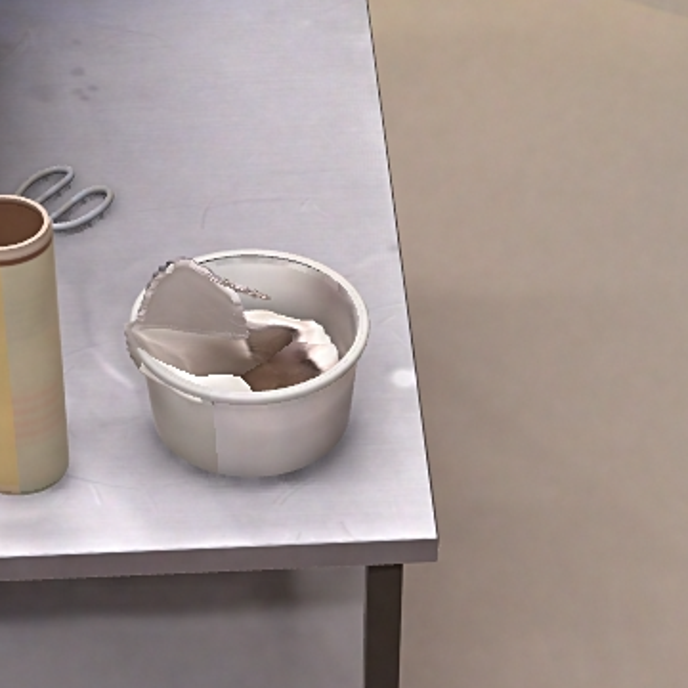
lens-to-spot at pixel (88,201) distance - 11.3 ft
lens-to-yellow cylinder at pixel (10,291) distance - 9.6 ft
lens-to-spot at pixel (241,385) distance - 10.1 ft
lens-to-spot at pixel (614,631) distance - 13.5 ft
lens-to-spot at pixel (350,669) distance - 11.3 ft
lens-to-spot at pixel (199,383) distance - 10.0 ft
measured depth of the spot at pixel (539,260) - 15.4 ft
